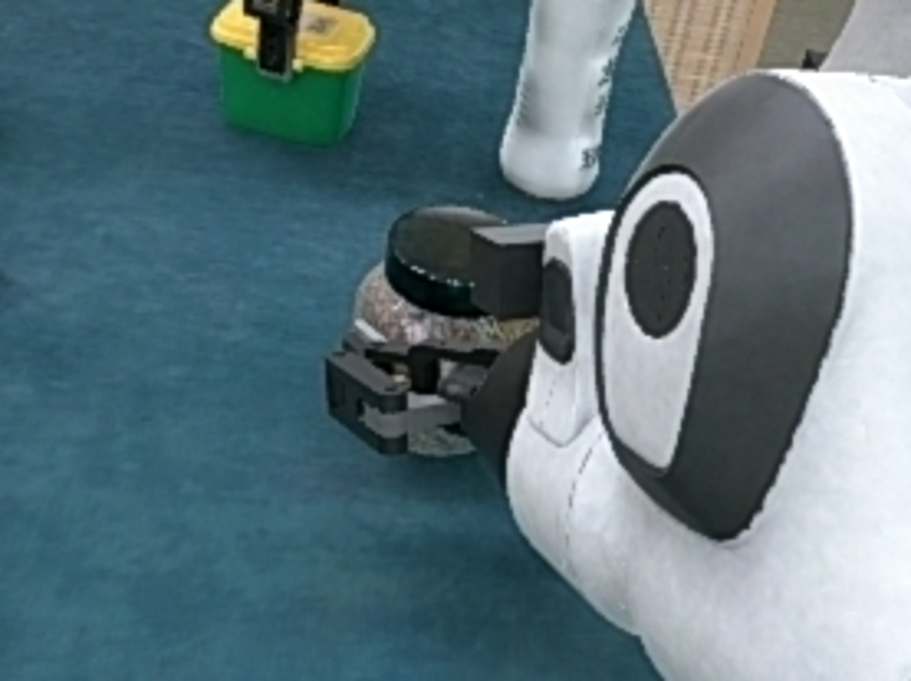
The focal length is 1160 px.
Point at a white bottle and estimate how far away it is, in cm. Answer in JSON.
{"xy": [560, 129], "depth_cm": 72.4}
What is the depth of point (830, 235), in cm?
24.3
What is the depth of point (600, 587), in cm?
34.0
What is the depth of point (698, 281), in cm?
25.7
